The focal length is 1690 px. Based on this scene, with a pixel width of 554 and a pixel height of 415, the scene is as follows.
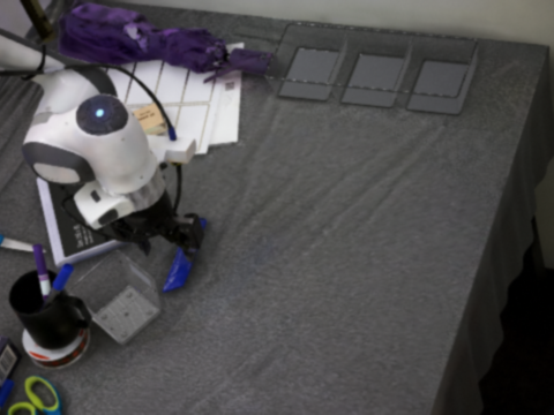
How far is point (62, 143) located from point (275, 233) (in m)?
0.421

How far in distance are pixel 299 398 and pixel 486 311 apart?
0.348m

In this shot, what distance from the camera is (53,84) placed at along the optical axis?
238.8 centimetres

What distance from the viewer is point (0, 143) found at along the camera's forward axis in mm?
2847

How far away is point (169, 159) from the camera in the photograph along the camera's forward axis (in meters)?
2.461

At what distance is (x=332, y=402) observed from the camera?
2.380 metres

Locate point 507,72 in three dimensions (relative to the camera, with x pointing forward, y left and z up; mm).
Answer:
(2684, -365, 215)

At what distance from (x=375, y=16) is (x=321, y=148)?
0.264m

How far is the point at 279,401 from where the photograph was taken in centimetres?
240.3

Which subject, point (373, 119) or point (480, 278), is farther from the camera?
point (373, 119)

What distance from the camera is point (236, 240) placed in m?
2.602

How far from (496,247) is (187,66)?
62.3 centimetres

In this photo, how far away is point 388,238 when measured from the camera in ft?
8.323

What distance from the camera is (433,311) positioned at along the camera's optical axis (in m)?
2.435

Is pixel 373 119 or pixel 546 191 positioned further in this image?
pixel 546 191

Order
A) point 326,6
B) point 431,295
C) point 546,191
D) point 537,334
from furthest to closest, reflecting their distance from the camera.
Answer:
1. point 537,334
2. point 546,191
3. point 326,6
4. point 431,295

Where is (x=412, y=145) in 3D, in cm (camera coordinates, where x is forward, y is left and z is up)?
(263.6, -21.2, 9.6)
